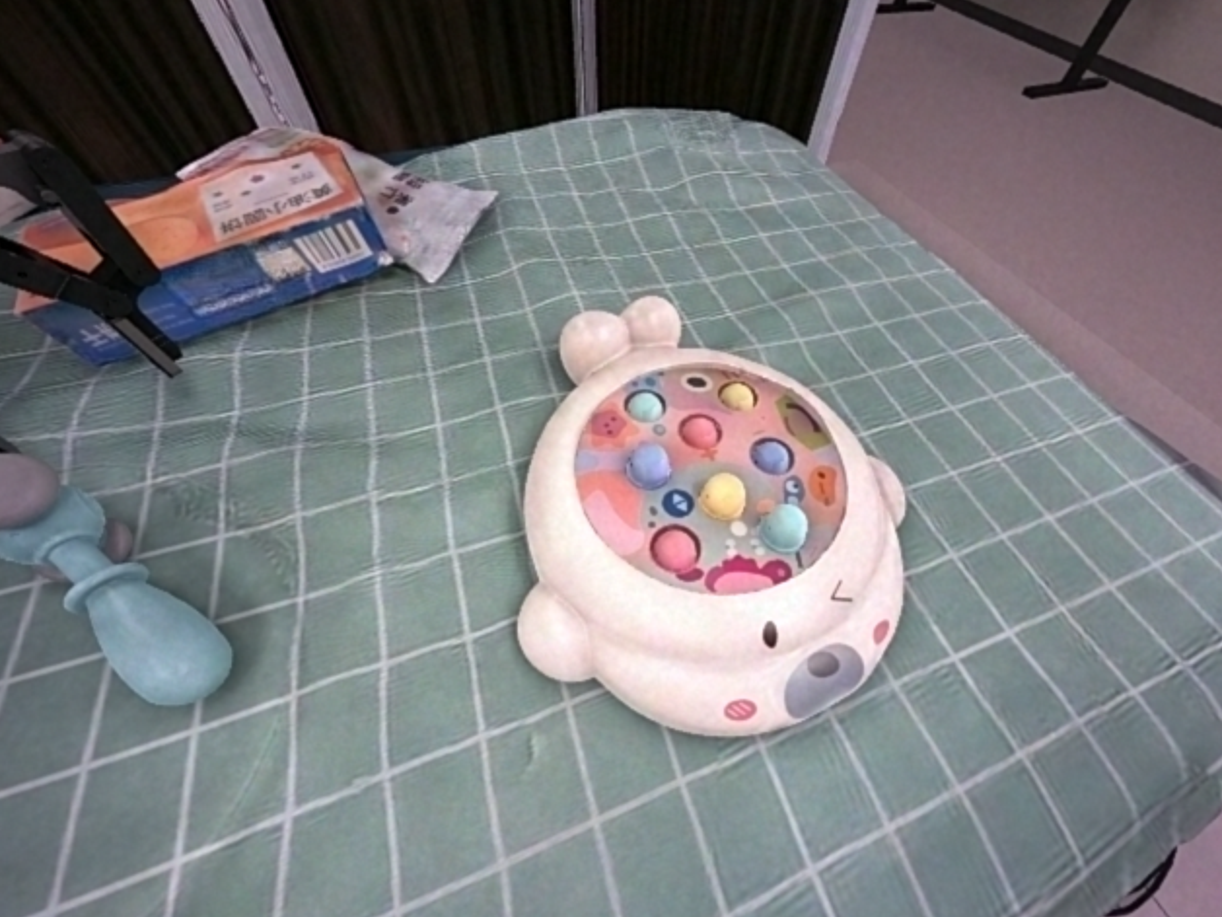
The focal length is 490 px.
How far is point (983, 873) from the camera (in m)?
0.208
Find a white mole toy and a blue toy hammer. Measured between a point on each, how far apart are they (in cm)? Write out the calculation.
White mole toy: pixel (755, 583), depth ≈ 22.3 cm
Blue toy hammer: pixel (168, 660), depth ≈ 20.3 cm
Difference in the image plane ≈ 24.7 cm
Depth difference = 22.3 - 20.3 = 2.0 cm
Total distance = √(difference in the image plane² + depth difference²) = √(24.7² + 2.0²) = 24.8 cm
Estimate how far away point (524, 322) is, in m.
0.378
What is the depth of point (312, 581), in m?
0.255
